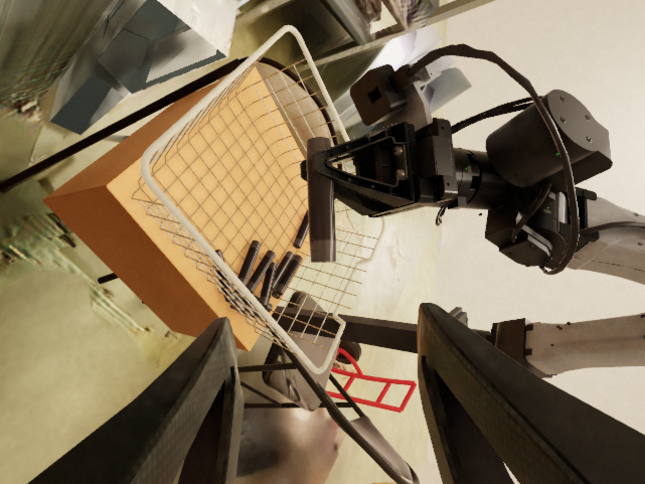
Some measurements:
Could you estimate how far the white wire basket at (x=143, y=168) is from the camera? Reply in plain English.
The camera is separated from the white wire basket at (x=143, y=168) by 422 millimeters.

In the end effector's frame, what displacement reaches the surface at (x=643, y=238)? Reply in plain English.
Measured from the fingertips in the gripper frame, the surface at (x=643, y=238) lies 306 millimeters right, 105 millimeters down and 213 millimeters forward.

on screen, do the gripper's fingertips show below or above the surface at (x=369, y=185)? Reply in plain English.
In the image, the gripper's fingertips are below the surface at (x=369, y=185).

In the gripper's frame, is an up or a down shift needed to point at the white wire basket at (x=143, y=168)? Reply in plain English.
In the end effector's frame, the vertical direction toward the white wire basket at (x=143, y=168) is down.

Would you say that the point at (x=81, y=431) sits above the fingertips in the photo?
No.

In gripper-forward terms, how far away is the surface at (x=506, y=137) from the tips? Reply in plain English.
The approach depth from the fingertips to the surface at (x=506, y=137) is about 231 millimeters.

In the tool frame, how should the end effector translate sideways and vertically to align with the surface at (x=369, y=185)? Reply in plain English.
To center the surface at (x=369, y=185) on the tool axis, the gripper moves 54 millimeters right and 49 millimeters down.

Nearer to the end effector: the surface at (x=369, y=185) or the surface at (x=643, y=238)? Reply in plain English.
From the fingertips, the nearer of the surface at (x=643, y=238) and the surface at (x=369, y=185) is the surface at (x=369, y=185).

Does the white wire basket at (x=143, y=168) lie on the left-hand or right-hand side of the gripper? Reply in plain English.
In this image, the white wire basket at (x=143, y=168) sits on the gripper's left.

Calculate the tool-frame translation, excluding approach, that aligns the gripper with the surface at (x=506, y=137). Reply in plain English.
The sideways and vertical offset from the gripper's axis to the surface at (x=506, y=137) is 168 millimeters right and 17 millimeters down.

